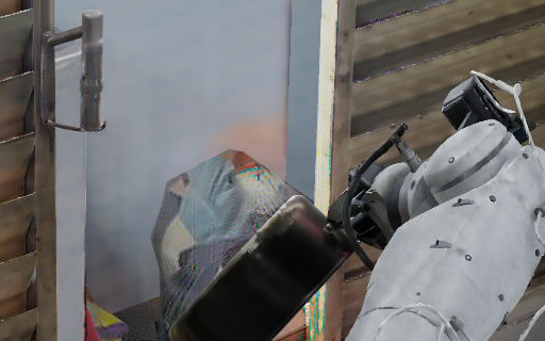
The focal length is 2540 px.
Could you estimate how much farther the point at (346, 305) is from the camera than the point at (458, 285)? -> I'd say 2.4ft.
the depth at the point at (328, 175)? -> The point at (328, 175) sits about 7.9ft away.
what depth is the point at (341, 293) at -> Around 8.1ft.
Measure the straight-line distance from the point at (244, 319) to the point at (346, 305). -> Straight line: 1.4ft.
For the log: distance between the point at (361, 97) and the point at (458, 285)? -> My estimate is 2.1ft.
